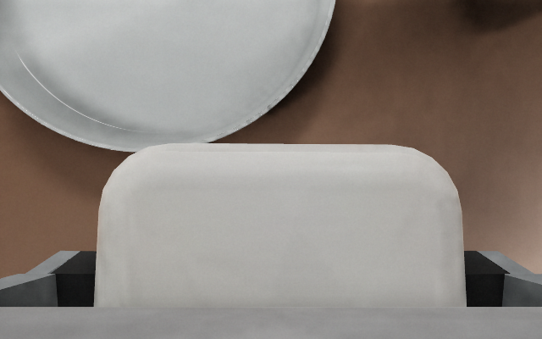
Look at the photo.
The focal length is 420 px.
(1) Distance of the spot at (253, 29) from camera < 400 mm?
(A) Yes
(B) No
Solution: (A)
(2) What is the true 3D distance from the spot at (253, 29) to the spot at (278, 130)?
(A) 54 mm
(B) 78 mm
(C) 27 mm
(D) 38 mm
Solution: (A)
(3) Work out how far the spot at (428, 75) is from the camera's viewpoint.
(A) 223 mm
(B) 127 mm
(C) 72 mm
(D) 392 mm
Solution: (A)
